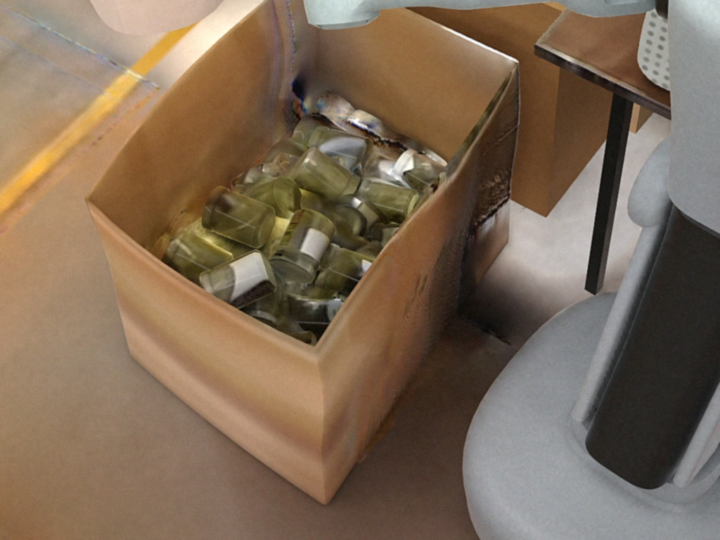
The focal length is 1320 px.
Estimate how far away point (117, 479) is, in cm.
247.8
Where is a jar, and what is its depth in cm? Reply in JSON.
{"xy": [299, 264], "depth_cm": 236.8}
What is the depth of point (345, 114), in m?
2.697
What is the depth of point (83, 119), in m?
2.953
